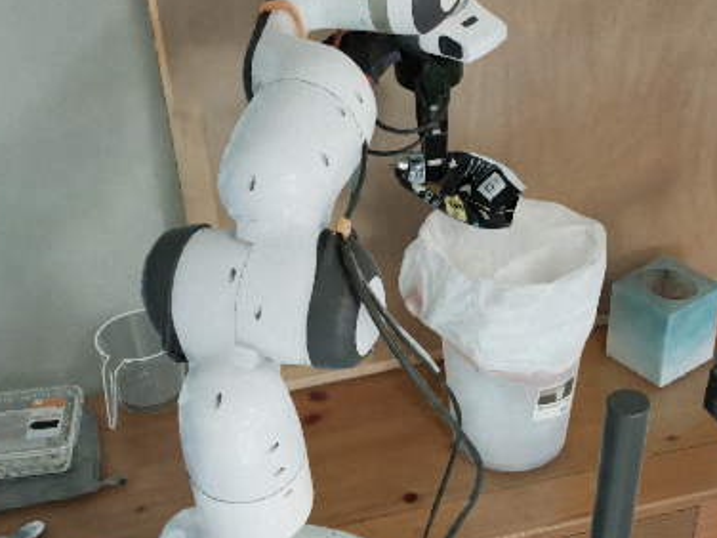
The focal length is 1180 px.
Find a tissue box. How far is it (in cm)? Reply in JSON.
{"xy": [643, 315], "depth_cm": 169.6}
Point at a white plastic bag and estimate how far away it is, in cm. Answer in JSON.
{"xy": [540, 323], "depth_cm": 142.3}
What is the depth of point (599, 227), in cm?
147.5
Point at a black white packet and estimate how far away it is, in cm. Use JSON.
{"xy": [452, 197], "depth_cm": 143.7}
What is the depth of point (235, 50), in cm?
151.1
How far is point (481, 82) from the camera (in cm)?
159.6
